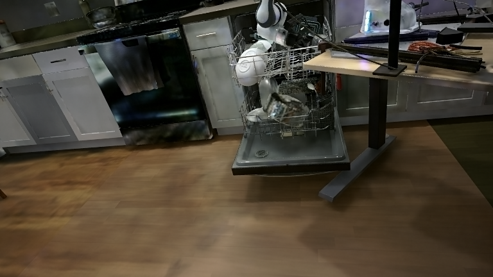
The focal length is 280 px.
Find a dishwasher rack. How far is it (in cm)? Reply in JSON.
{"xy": [298, 129], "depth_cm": 162.2}
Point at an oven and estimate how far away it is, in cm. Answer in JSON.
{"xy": [152, 60], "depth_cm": 186.6}
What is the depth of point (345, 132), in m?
1.97
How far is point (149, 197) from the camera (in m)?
1.75
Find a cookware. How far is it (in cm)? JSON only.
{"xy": [104, 16], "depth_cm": 228.0}
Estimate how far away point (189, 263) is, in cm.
127.9
